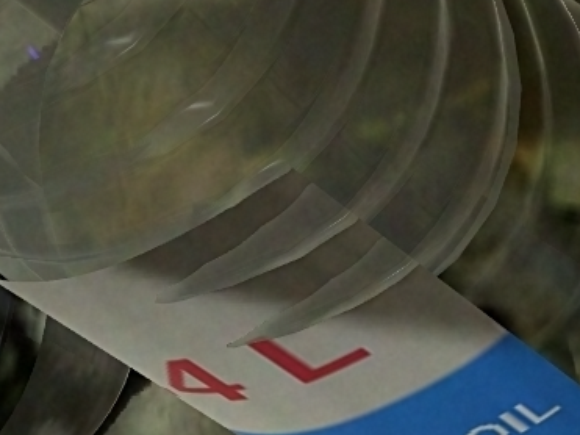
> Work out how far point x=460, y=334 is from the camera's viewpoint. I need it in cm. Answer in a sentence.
The range from the camera to point x=460, y=334 is 53.8 cm.
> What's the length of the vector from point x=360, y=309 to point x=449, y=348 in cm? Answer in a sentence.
As the crow flies, point x=360, y=309 to point x=449, y=348 is 2.2 cm.
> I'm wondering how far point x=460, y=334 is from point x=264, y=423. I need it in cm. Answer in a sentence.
Taking depth into account, point x=264, y=423 and point x=460, y=334 are 3.7 cm apart.
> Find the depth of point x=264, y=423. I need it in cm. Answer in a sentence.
The camera sees point x=264, y=423 at a depth of 55.4 cm.
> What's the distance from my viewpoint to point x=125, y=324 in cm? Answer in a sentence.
From the lens, point x=125, y=324 is about 52.1 cm away.
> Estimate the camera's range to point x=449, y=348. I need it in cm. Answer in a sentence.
The distance between the lens and point x=449, y=348 is 54.0 cm.
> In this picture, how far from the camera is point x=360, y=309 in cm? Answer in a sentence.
From the viewpoint of this photo, point x=360, y=309 is 52.5 cm away.
